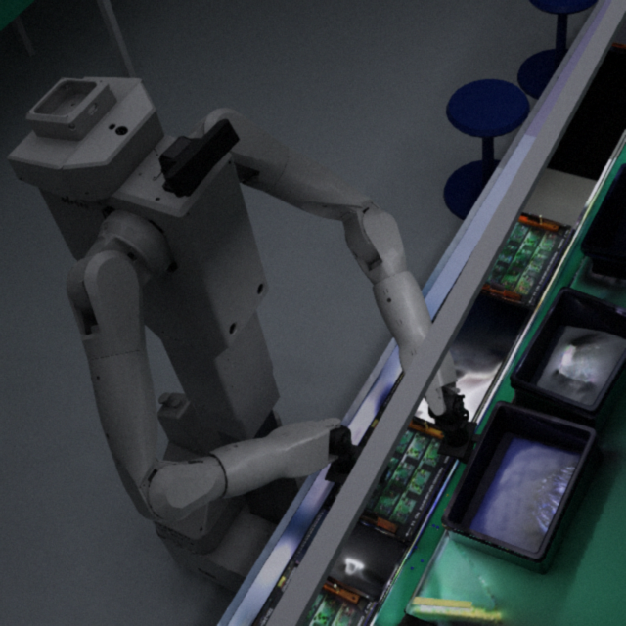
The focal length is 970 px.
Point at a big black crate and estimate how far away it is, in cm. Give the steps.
Location: (503, 474)
Edges: (490, 555), (556, 416)
Size in the image = sqrt((556 - 490)^2 + (555 - 416)^2) = 154 px
Physical size ≈ 32.1 cm
Depth = focal length * physical size / size in the image = 970 * 32.1 / 154 = 202.2 cm
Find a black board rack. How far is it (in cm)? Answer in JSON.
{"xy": [385, 527], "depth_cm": 231.2}
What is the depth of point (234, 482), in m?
1.960
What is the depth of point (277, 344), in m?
3.696
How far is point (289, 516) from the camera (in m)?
2.562
